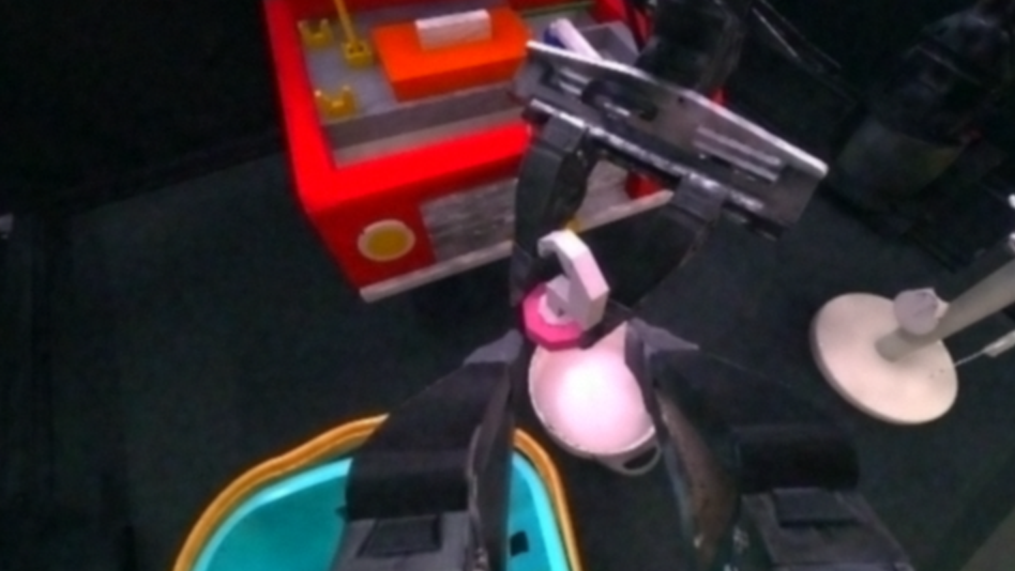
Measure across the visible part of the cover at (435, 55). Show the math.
Real size: about 12.1 cm
Endpoints: (382, 66), (532, 36)
Size in pixels = sqrt((532 - 382)^2 + (66 - 36)^2) = 153 px
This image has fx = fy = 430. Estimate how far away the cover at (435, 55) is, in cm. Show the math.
Distance = focal length * real size / size in pixels = 430 * 12.1 / 153 = 34.0 cm
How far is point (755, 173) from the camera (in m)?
0.206
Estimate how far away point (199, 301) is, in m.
0.430
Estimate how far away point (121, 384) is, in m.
0.379
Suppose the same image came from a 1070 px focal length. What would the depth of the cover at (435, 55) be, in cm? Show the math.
Distance = focal length * real size / size in pixels = 1070 * 12.1 / 153 = 84.6 cm
